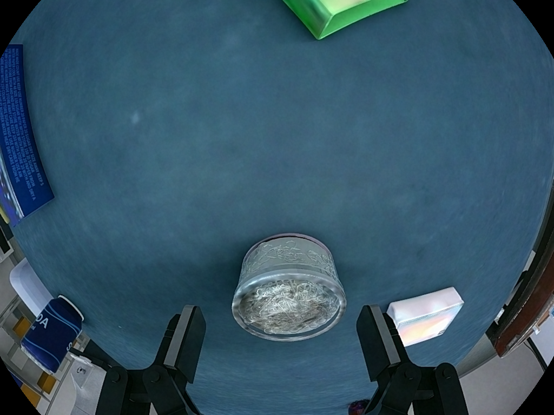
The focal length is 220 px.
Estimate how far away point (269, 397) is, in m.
0.27
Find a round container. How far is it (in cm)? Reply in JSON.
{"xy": [279, 245], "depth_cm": 11.3}
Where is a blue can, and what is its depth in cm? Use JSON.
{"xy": [63, 326], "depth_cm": 15.3}
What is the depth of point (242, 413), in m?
0.36
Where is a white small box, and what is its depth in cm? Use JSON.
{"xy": [436, 312], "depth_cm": 13.0}
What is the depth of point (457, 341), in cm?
21.2
